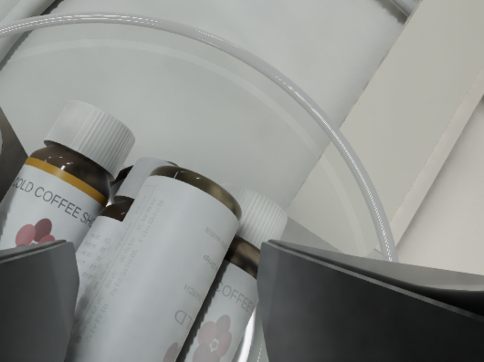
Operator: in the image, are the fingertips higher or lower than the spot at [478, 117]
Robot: Lower.
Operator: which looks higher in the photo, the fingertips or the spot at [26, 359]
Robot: The fingertips.
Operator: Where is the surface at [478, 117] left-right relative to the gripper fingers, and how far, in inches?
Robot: Right by 4.3 inches.
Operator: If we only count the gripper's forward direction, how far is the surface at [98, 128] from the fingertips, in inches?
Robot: 1.7 inches.
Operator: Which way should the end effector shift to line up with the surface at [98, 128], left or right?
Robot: Left.
